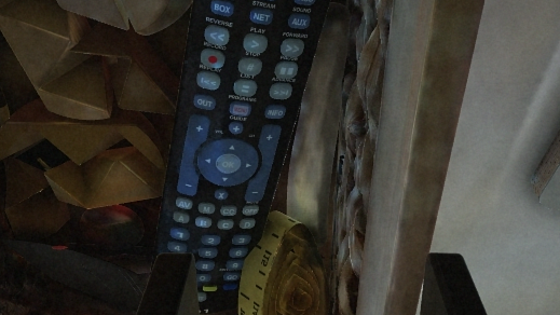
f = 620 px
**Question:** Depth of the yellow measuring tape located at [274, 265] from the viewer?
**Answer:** 29.1 cm

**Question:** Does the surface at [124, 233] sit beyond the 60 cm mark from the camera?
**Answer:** No

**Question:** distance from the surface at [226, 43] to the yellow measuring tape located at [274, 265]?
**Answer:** 11.5 cm

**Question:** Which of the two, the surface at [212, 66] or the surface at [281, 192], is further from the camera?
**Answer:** The surface at [281, 192]

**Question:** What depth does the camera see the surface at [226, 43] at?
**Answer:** 22.4 cm

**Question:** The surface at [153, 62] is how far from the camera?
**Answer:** 25.6 cm

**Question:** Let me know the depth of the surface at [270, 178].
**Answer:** 26.9 cm

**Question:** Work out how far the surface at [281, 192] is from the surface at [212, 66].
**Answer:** 10.2 cm

